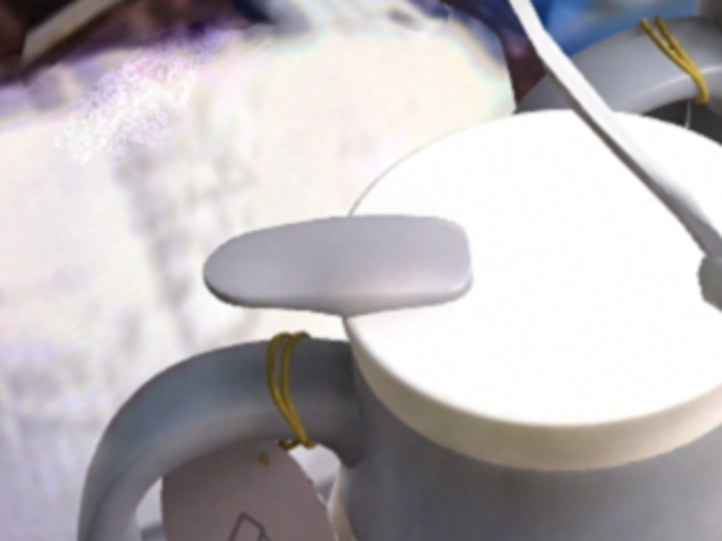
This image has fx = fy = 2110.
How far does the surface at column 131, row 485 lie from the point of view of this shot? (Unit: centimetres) 43.1
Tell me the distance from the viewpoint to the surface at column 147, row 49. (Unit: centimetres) 88.9
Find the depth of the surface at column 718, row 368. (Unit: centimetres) 37.7
